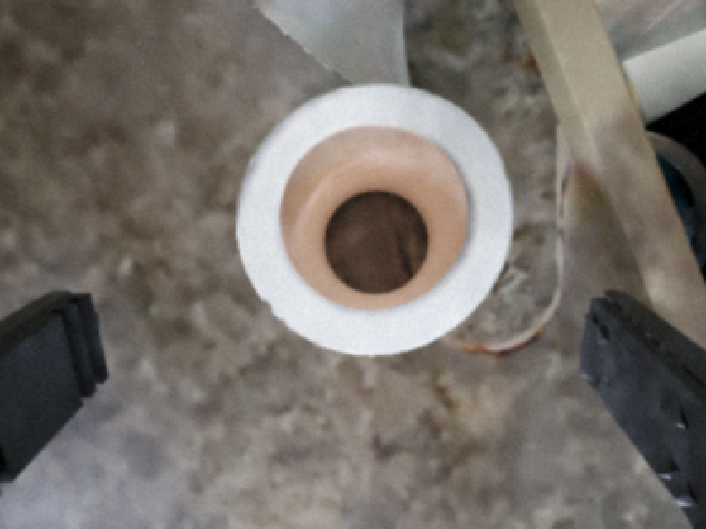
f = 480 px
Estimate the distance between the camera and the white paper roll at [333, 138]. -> 12.8 centimetres
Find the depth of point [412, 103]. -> 12.2 centimetres
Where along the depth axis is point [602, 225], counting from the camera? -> 21.2 centimetres
